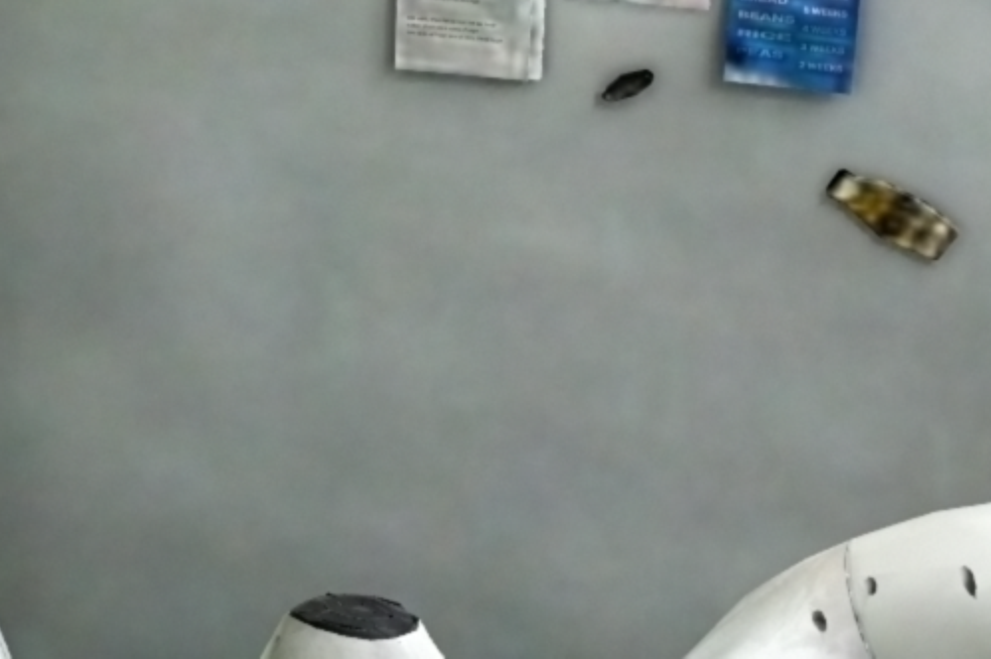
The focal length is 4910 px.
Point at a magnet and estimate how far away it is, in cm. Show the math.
Location: (926, 225)
Edge pixels: (830, 182), (953, 244)
Apparent size = sqrt((953 - 830)**2 + (244 - 182)**2) = 138 px
True size ~ 8.5 cm
Distance from the camera = focal length * true size / apparent size = 4910 * 8.5 / 138 = 302.4 cm
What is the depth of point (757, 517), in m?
3.177
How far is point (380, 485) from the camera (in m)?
3.243
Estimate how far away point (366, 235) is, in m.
3.148
